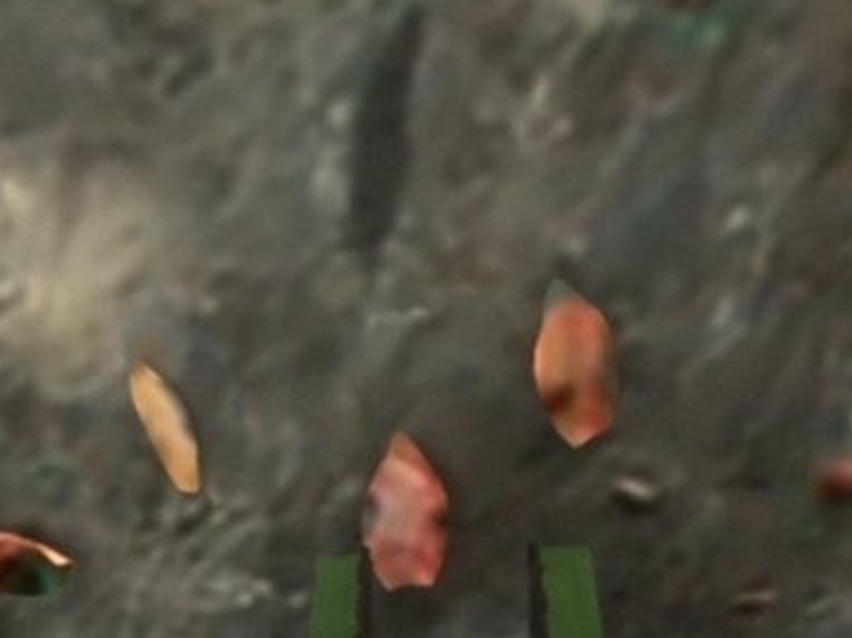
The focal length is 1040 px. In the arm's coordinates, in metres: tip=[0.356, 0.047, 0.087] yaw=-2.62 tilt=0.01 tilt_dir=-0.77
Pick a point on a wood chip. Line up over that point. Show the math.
Wood chip: at (407, 556)
Going straight down, the gripper lands at: (454, 537)
Gap right in the image ≈ -0.008 m
Gap up in the image ≈ -0.001 m
Image right, in the arm's axes = (cos(yaw), sin(yaw)) = (cos(-2.62), sin(-2.62)) = (-0.867, -0.498)
Image up, in the arm's axes = (-sin(yaw), cos(yaw)) = (0.498, -0.867)
Move = gap right × image right + gap up × image up = -0.008 × (-0.867, -0.498) + (-0.001) × (0.498, -0.867) = (0.006, 0.005) m
New position = tip + move = (0.356, 0.047) + (0.006, 0.005) = (0.362, 0.052) m
Distance to move = √(0.006² + 0.005²) = 0.008 m
Lined up already (within 0.02 m)? 0.008 < 0.02, so yes
